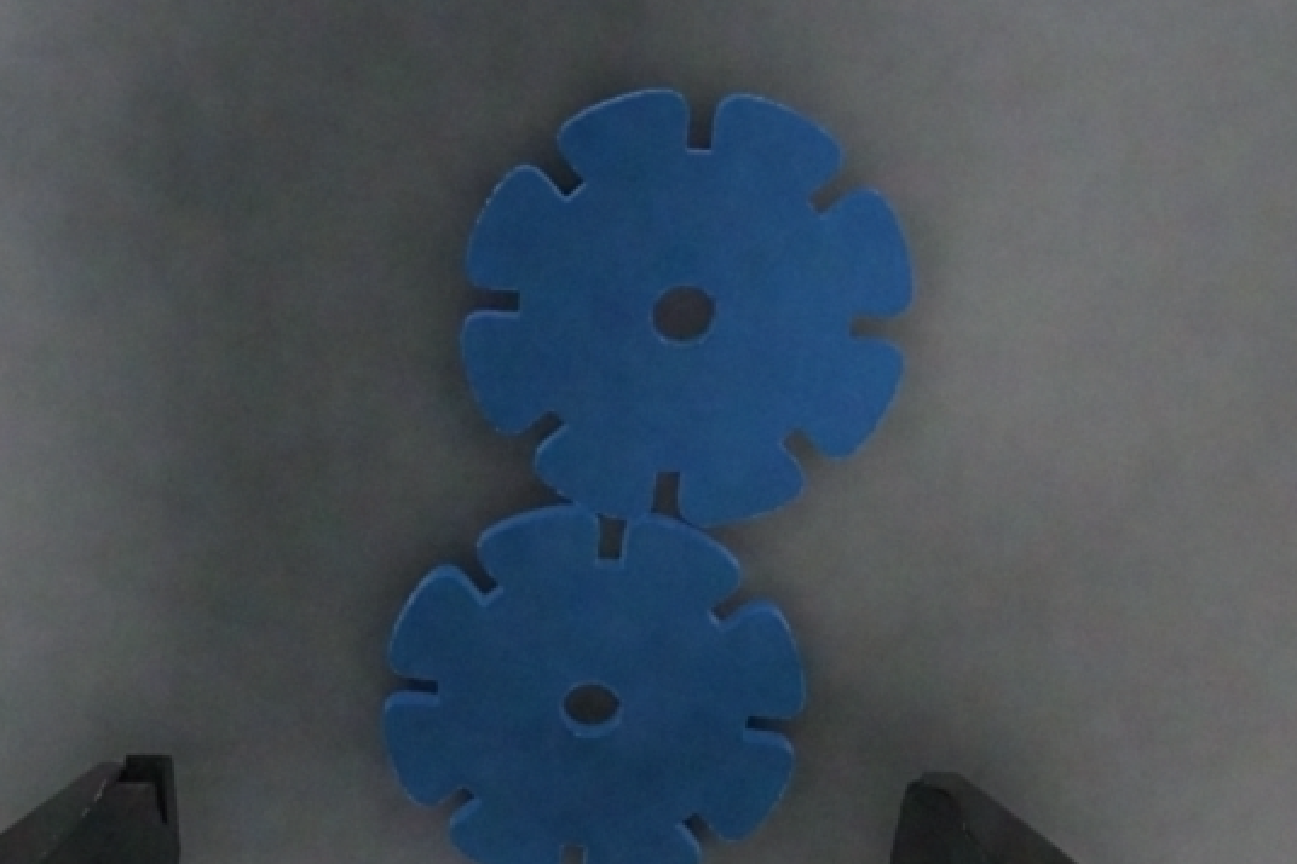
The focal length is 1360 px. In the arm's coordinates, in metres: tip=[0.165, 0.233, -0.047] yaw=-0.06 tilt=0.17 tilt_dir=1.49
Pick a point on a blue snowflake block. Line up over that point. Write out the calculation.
Blue snowflake block: at (470, 637)
Spot straight below the gripper: (527, 738)
Gap right in the image ≈ -0.005 m
Gap up in the image ≈ 0.009 m
Image right, in the arm's axes = (cos(yaw), sin(yaw)) = (cos(-0.06), sin(-0.06)) = (0.998, -0.060)
Image up, in the arm's axes = (-sin(yaw), cos(yaw)) = (0.060, 0.998)
Move = gap right * image right + gap up * image up = -0.005 * (0.998, -0.060) + 0.009 * (0.060, 0.998) = (-0.004, 0.009) m
Target = tip + move = (0.165, 0.233) + (-0.004, 0.009) = (0.161, 0.242) m
Distance to move = sqrt((-0.004)^2 + 0.009^2) = 0.010 m
Lined up to begin with (within 0.02 m)? 0.010 < 0.02, so yes
